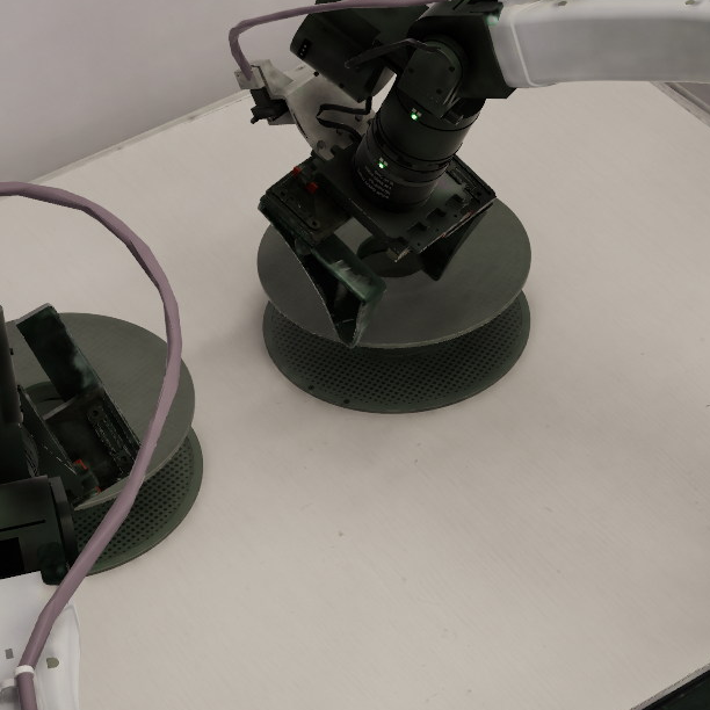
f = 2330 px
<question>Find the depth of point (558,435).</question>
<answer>About 1.65 meters.</answer>
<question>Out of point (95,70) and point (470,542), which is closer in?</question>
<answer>Point (470,542).</answer>
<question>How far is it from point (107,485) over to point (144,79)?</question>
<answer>About 0.79 meters.</answer>
